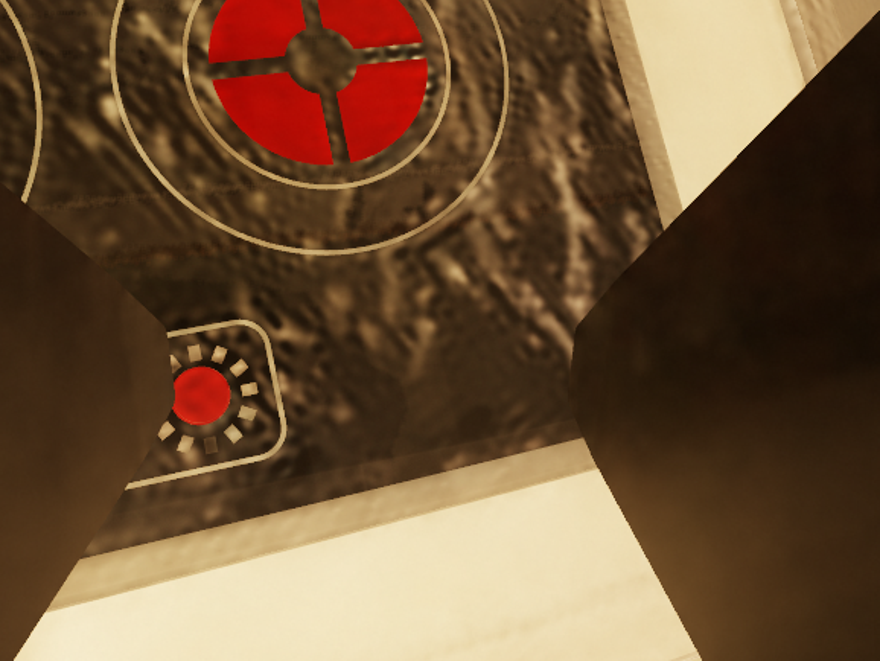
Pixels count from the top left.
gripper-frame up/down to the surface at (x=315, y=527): down by 0.053 m
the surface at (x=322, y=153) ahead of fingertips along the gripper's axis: 0.072 m
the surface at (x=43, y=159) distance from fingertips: 0.093 m
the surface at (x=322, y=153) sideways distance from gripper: left by 0.013 m
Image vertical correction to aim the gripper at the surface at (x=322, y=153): up
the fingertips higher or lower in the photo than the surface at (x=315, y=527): higher
